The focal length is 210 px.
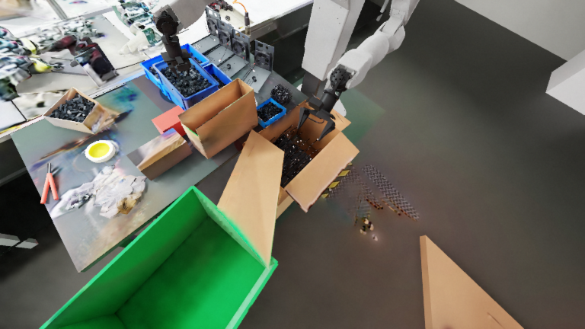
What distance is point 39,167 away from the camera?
845mm

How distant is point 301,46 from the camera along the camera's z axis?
8.244 feet

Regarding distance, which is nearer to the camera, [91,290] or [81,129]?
[91,290]

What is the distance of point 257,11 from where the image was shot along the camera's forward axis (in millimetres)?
1609

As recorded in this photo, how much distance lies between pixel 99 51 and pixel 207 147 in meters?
0.75

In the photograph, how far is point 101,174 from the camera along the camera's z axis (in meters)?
0.87

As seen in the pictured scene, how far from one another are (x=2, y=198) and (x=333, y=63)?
219.8cm

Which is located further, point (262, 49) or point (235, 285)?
point (262, 49)

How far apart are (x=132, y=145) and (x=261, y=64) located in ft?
2.64

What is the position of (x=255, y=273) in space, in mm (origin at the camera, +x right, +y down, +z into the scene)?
(-191, 564, 1095)

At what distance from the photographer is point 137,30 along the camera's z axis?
1145mm

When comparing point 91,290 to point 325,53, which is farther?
point 325,53

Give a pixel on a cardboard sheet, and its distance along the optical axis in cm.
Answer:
[256, 180], 92.4 cm

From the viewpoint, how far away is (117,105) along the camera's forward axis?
1.03m

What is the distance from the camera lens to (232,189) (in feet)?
2.90

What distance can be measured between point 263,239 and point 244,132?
0.52 meters

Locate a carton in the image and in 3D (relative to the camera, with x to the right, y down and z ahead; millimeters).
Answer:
[153,164], at (-547, 2, 834)

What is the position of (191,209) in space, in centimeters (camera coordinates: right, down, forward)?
(-46.9, 20.7, 98.5)

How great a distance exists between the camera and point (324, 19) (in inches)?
39.67

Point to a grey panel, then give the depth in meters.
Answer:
[225,34], 1.232 meters
